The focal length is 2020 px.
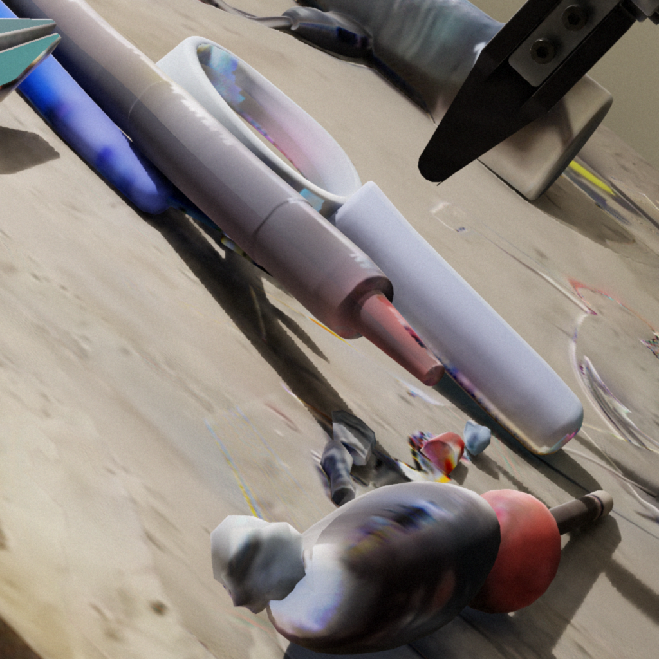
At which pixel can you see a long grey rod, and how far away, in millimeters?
(235, 195), 440 millimeters

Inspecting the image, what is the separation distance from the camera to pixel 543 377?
0.496 m

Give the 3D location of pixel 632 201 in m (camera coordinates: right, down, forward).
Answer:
(0.135, -0.057, 0.900)

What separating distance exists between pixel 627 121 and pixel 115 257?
661mm

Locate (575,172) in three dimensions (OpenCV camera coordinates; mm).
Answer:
(105, -67, 867)

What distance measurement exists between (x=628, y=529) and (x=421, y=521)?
0.193 metres

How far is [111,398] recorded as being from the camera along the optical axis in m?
0.369

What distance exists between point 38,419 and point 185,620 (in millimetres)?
47

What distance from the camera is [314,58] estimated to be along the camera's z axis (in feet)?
2.356

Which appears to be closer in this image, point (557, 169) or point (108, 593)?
point (108, 593)

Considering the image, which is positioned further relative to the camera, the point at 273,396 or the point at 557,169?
the point at 557,169

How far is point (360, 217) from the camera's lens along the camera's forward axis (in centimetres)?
49.0

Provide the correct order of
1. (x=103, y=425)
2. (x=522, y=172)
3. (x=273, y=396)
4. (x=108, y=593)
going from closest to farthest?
(x=108, y=593), (x=103, y=425), (x=273, y=396), (x=522, y=172)

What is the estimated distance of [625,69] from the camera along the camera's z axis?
3.444 feet

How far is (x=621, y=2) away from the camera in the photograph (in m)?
0.438

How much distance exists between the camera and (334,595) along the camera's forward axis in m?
0.306

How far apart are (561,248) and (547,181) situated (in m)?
0.044

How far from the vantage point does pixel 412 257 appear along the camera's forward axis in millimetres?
493
